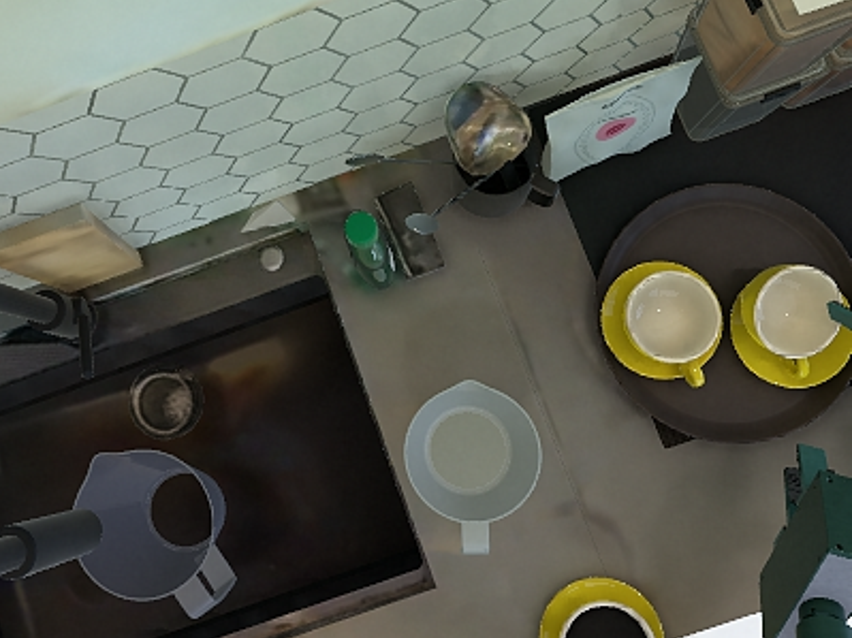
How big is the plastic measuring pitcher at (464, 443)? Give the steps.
Real size ~ 13.0 cm
Opposite edges: (431, 399), (514, 509)
Apparent size = sqrt((514 - 431)**2 + (509 - 399)**2) = 138 px
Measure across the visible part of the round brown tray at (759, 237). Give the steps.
Real size ~ 27.8 cm
Opposite edges: (723, 184), (723, 443)
Apparent size = 443 - 184 = 259 px
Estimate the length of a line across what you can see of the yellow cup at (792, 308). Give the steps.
Real size ~ 9.9 cm
Opposite edges: (758, 274), (828, 344)
Apparent size = sqrt((828 - 758)**2 + (344 - 274)**2) = 99 px
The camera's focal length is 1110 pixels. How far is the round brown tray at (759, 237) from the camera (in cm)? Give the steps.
Distance from the camera = focal length * real size / apparent size = 1110 * 27.8 / 259 = 119.1 cm
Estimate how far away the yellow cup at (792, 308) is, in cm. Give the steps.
Distance from the camera = focal length * real size / apparent size = 1110 * 9.9 / 99 = 111.0 cm
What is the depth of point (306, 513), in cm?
141.7
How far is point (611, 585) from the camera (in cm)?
115.7
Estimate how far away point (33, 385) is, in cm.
136.6
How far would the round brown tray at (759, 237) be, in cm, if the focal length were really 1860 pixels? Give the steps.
Distance from the camera = focal length * real size / apparent size = 1860 * 27.8 / 259 = 199.6 cm
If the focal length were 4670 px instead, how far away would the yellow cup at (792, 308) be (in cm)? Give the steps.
Distance from the camera = focal length * real size / apparent size = 4670 * 9.9 / 99 = 467.0 cm
